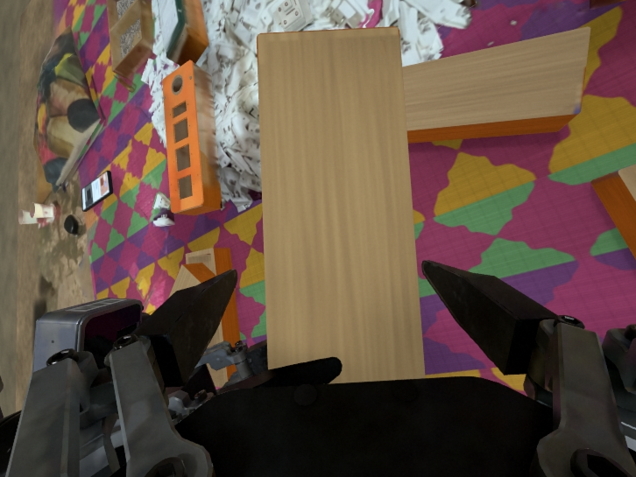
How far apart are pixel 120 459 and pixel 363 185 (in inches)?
6.38

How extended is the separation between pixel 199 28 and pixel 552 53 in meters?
0.491

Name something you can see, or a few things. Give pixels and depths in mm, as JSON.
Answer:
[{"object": "long orange box", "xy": [191, 114], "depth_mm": 370}, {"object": "white socket", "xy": [299, 14], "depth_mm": 329}, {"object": "long wooden block", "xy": [341, 300], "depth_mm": 117}, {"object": "patterned cushion", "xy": [68, 95], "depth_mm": 663}, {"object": "wooden tray", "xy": [146, 28], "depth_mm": 539}]

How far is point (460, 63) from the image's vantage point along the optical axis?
0.254 metres

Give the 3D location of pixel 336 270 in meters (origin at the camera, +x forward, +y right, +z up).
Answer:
(0.118, 0.009, -0.016)

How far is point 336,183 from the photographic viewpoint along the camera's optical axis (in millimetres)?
120

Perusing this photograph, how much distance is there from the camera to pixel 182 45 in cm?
39.2

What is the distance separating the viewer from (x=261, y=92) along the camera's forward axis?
0.121 metres

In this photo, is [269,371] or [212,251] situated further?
[212,251]

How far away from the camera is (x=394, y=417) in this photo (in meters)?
0.042

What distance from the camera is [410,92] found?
0.903ft

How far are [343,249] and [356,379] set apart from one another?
0.064 meters

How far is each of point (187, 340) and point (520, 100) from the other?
33.2cm

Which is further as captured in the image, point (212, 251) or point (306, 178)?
point (212, 251)

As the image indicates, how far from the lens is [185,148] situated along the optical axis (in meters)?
0.419

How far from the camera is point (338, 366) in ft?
0.373

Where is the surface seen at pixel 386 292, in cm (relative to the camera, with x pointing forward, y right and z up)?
(11.8, 3.4, -2.7)

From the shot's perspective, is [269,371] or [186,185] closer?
[269,371]
